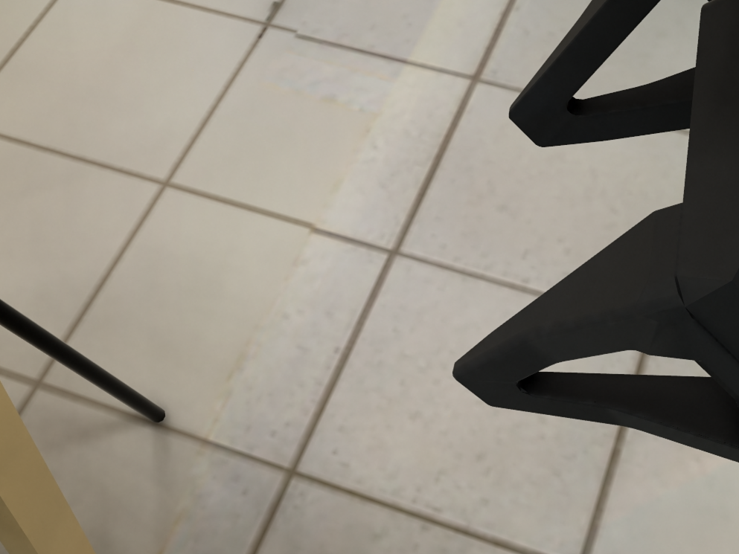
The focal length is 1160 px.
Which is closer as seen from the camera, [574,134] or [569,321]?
[569,321]

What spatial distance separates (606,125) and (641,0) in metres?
0.040

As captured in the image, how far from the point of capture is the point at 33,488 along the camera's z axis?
0.945 m

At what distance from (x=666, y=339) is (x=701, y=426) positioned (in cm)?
4.4

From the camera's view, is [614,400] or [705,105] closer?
[705,105]

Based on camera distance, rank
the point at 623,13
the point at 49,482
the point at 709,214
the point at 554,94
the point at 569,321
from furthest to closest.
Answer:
1. the point at 49,482
2. the point at 554,94
3. the point at 623,13
4. the point at 569,321
5. the point at 709,214

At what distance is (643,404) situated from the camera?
23.3 centimetres

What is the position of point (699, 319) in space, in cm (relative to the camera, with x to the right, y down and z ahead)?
(5.2, 0.7, 18.2)

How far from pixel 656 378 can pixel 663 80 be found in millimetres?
87

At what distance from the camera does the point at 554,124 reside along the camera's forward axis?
0.969 feet

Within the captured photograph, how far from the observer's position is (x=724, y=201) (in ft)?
0.610

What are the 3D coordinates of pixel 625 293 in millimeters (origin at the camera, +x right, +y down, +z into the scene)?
(42, 3, 190)

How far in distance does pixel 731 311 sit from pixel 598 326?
2.6 cm

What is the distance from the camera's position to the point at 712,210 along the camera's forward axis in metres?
0.186

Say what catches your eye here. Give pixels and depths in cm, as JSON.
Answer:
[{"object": "thin black rod", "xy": [129, 393], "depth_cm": 118.7}]

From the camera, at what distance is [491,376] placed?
24.4 cm

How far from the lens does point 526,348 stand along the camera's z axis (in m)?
0.227

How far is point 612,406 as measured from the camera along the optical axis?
9.29 inches
